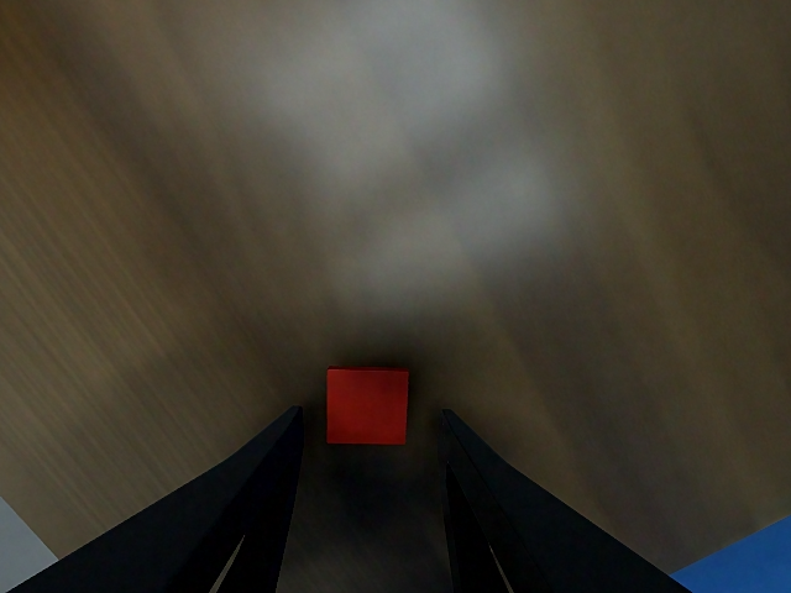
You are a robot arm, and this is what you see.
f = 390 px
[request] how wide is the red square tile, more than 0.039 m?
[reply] no
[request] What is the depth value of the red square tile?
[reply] 0.123 m
